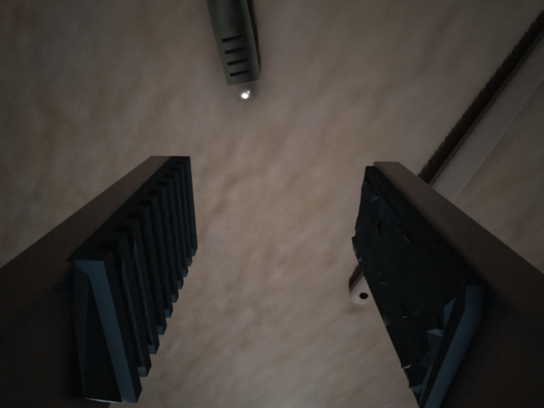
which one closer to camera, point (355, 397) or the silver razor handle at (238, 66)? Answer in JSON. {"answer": "silver razor handle at (238, 66)"}
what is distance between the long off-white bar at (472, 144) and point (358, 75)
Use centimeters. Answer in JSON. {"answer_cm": 5.1}
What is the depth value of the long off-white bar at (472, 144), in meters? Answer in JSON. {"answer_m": 0.121}
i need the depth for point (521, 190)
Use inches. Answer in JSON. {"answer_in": 5.4}
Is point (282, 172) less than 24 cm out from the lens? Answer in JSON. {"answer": true}
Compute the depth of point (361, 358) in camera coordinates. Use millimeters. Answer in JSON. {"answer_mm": 178}
